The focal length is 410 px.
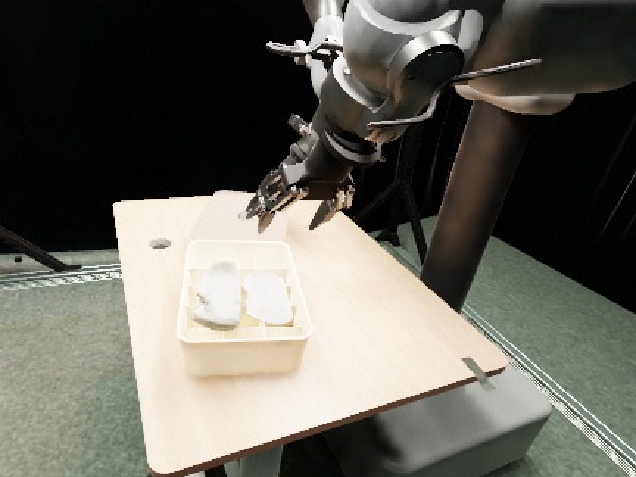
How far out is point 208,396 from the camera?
56.1 centimetres

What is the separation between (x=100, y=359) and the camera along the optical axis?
54.99 inches

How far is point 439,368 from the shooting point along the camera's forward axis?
26.63 inches

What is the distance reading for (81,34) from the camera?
5.383ft

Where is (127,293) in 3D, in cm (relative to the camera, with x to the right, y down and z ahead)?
(-35.2, 10.3, 73.6)

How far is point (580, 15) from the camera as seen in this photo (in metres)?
0.317

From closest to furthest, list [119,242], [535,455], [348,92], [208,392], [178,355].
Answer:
[348,92], [208,392], [178,355], [119,242], [535,455]

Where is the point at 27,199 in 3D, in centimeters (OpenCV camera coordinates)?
(-132.5, -17.3, 182.5)

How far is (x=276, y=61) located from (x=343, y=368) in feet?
5.656

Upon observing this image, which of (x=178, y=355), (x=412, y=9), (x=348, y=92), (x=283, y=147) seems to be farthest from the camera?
(x=283, y=147)

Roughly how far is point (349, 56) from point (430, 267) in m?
0.783

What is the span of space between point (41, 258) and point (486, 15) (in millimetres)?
1900

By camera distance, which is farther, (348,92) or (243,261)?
(243,261)

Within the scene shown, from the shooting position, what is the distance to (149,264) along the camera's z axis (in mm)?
830

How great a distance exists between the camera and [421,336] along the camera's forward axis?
2.443 ft

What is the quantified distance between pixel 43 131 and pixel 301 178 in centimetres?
175.9

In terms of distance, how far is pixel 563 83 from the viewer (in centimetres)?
37.2

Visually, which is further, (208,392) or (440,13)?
(208,392)

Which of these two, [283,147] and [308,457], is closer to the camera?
[308,457]

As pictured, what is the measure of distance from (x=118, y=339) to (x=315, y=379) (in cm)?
116.6

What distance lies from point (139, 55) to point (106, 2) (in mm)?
207

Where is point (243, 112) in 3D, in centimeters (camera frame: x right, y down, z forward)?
(-37.6, -62.0, 206.7)

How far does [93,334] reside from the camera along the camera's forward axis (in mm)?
1500
